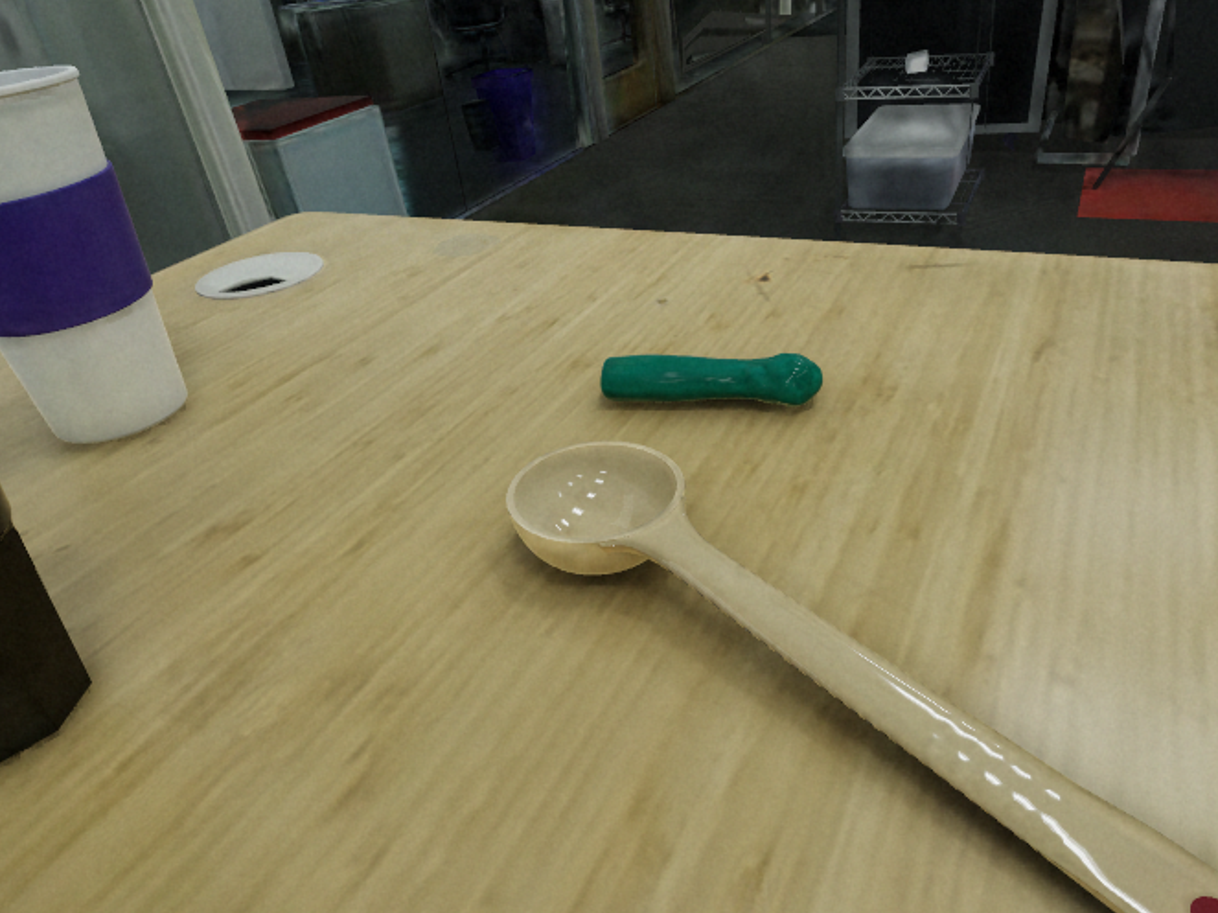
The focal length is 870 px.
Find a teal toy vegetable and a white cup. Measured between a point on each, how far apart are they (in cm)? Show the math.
Teal toy vegetable: at (755, 376), depth: about 39.8 cm
White cup: at (48, 231), depth: about 38.0 cm
Offset in the image plane: about 31.8 cm
Depth offset = 39.8 - 38.0 = 1.8 cm
Straight-line distance = sqrt(offset in the image plane^2 + depth offset^2) = sqrt(31.8^2 + 1.8^2) = 31.9 cm
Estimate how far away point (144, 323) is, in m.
0.432
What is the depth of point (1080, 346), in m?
0.428
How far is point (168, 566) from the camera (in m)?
0.349
